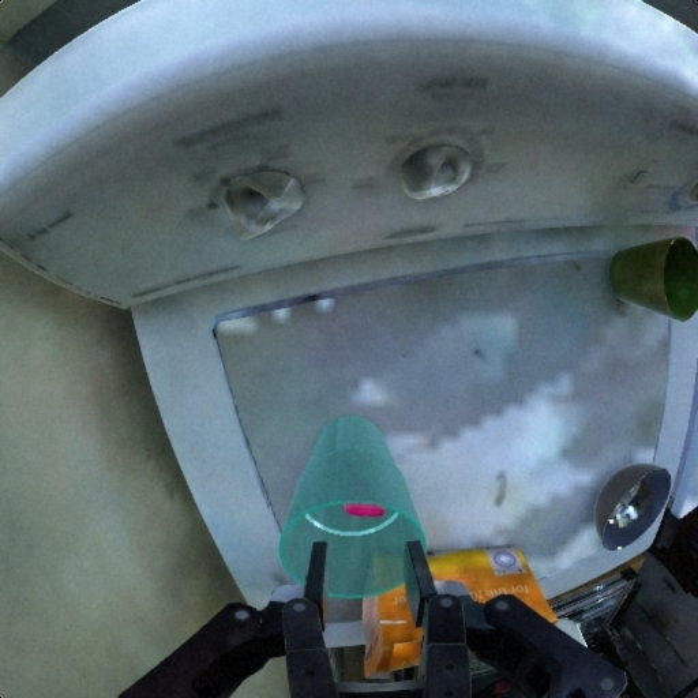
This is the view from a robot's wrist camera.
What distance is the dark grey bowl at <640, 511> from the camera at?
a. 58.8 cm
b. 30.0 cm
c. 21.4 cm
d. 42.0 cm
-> b
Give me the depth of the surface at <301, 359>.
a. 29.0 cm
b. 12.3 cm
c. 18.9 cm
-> a
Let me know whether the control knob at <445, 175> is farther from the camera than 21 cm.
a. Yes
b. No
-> b
